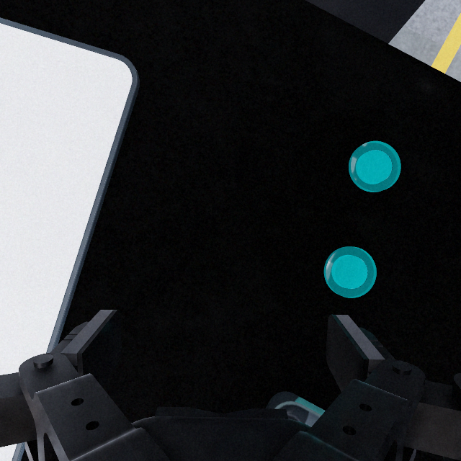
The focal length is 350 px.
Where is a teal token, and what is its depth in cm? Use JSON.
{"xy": [341, 275], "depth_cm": 19.1}
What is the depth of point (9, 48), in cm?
19.1
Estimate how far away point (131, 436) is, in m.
0.062
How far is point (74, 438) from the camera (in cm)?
6.4
